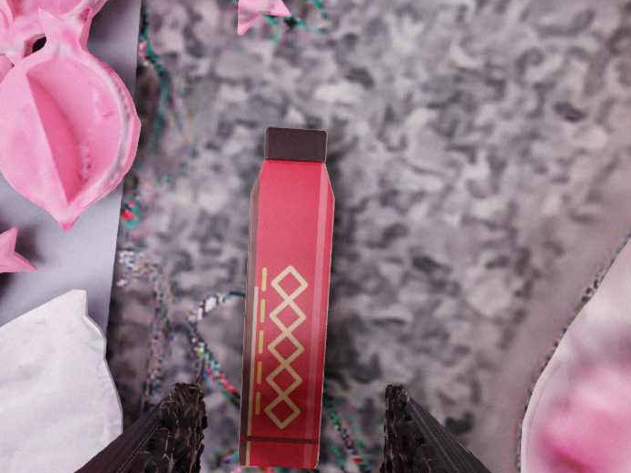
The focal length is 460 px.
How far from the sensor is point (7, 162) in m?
0.092

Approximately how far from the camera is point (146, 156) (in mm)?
106

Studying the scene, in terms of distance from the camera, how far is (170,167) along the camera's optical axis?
0.107 meters

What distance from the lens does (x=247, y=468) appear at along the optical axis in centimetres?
11.4

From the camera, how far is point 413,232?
110mm

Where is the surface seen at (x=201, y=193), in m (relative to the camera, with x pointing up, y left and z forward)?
(0.010, 0.027, 0.107)

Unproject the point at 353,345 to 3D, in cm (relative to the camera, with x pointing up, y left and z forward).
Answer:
(-2.6, -0.9, 11.2)

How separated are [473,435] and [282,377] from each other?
0.167 feet

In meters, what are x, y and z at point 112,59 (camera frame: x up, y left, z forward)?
(0.040, 0.046, 0.103)

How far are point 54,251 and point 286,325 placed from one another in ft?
0.187

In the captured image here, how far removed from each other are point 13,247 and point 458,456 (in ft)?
0.316

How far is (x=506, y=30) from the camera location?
0.106 meters

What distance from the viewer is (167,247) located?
0.356 ft

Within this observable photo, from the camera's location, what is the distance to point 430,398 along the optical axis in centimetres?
11.3

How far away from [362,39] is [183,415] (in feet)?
0.287

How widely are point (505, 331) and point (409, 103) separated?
2.34 inches

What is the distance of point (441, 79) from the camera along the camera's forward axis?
0.107m

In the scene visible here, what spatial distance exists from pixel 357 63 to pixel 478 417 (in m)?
0.090
